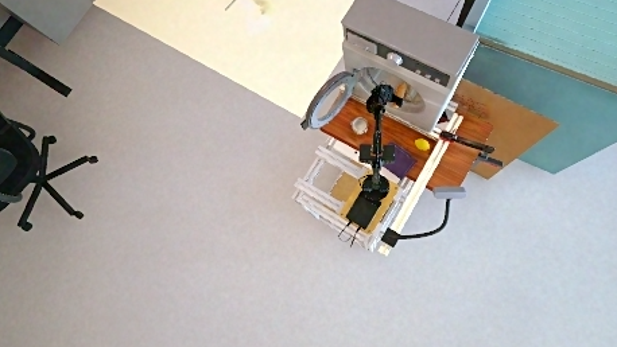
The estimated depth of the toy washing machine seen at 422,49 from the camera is 1.12 m.
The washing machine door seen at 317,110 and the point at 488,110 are 0.69 m apart.
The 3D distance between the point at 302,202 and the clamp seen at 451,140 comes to 0.63 m.
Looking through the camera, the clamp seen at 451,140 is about 1.49 m away.
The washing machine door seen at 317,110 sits 1.36 m from the camera.
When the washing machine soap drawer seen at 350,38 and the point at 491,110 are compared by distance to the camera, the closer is the washing machine soap drawer seen at 350,38.
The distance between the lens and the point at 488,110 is 1.52 m.
